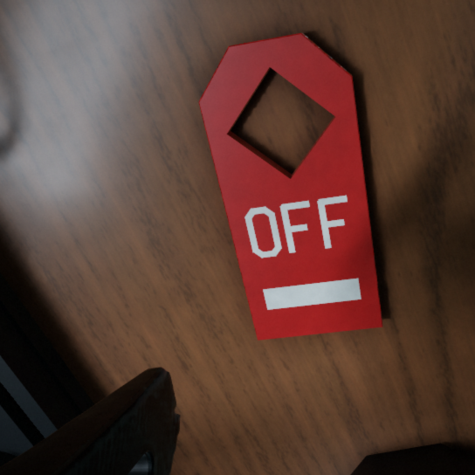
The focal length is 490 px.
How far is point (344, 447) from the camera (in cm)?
19.9
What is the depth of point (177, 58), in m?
0.140
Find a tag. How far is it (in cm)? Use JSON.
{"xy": [322, 264], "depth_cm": 15.9}
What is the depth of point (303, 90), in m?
0.137
